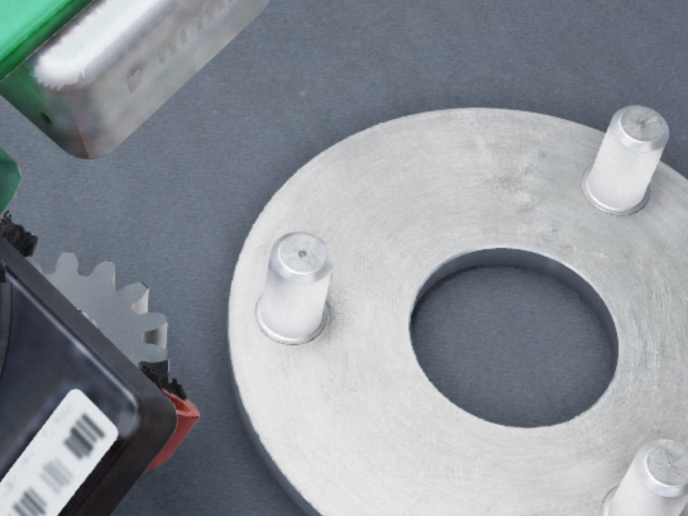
Q: Tell me the distance between the camera and the silver round plate at pixel (636, 219).
A: 0.475 meters
Q: Checking: how far is the surface at (650, 487) from my camera right now?
A: 0.404 meters
Q: Say the depth of the surface at (151, 206).
A: 0.468 meters
Q: Can you tell if the surface at (526, 397) is closer to the camera than the surface at (0, 388)? True or false?
A: false
Q: Find the depth of the surface at (390, 340).
A: 0.445 meters
Q: How far from the camera would you say the surface at (473, 505) is?
A: 0.423 meters
Q: At what distance from the camera does the surface at (424, 275) appear?
A: 0.457 meters
